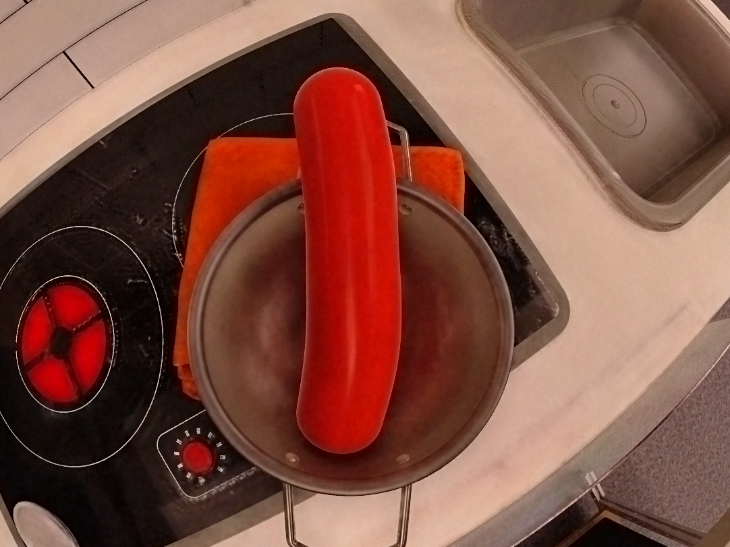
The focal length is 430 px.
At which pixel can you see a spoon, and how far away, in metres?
[50, 536], 0.125 metres

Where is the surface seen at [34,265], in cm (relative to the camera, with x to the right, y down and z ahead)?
(-15.7, -0.6, 15.9)

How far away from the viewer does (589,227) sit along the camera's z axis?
17.2 centimetres

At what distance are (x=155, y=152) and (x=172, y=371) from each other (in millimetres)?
99

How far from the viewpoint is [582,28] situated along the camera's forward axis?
28.1 cm

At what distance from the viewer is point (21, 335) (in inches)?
5.94

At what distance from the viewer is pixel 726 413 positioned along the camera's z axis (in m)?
0.755

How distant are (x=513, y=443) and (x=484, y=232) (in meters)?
0.084

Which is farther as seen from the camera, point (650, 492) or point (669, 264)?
point (650, 492)

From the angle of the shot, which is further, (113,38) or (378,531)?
(113,38)

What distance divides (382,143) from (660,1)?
349mm

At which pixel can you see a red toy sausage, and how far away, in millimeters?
[339,338], 109 millimeters

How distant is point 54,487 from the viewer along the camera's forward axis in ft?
0.441

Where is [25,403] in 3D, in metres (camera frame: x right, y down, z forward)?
(-0.154, 0.057, 0.143)

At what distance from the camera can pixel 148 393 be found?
14.7 centimetres

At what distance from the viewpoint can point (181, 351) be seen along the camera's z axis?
0.480 ft

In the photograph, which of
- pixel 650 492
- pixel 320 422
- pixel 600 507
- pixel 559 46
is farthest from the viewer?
pixel 650 492

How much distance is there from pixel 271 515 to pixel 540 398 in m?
0.113

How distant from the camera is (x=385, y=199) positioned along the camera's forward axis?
111 mm
